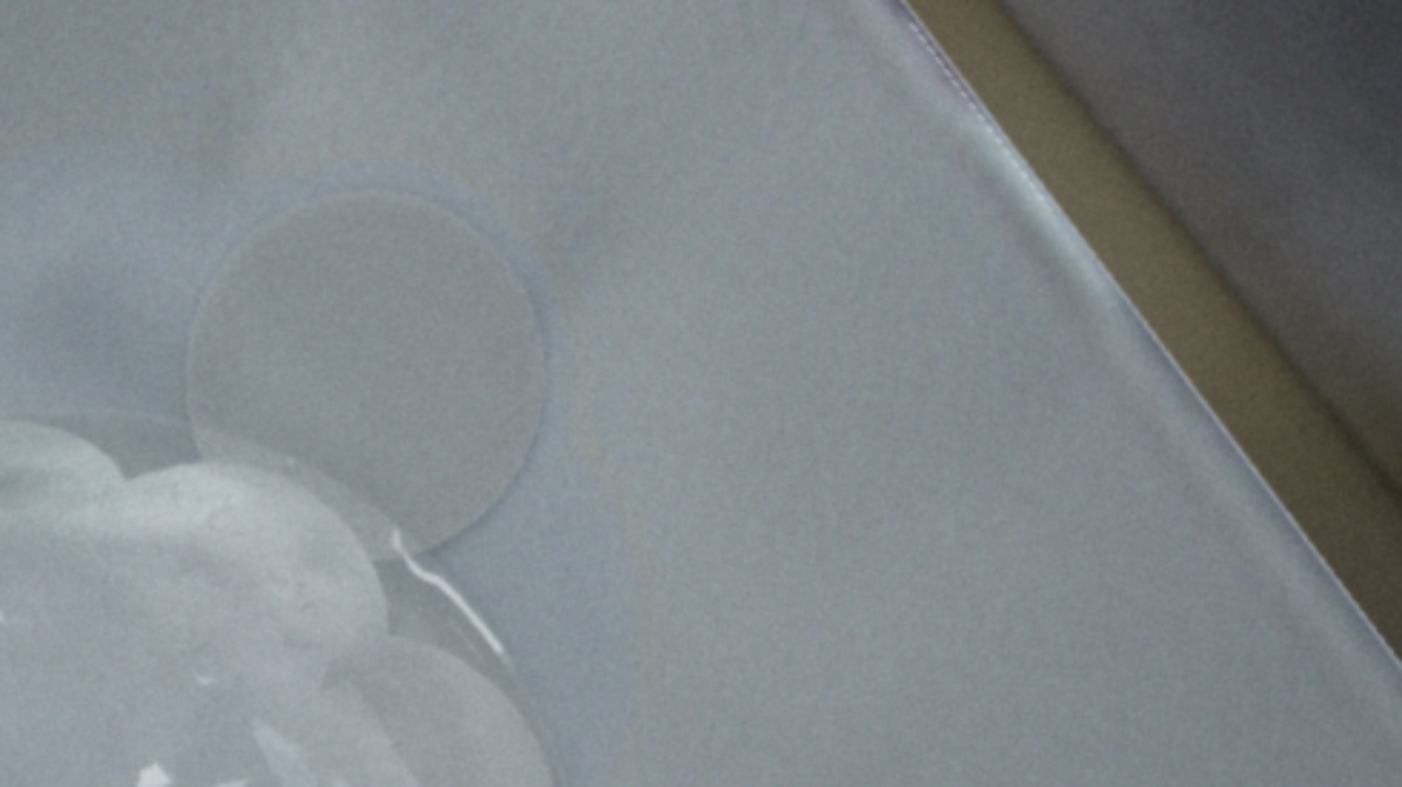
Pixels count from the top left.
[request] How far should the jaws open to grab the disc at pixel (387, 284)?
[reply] About 5.1 cm.
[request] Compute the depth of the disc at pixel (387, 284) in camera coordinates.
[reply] About 23.9 cm.
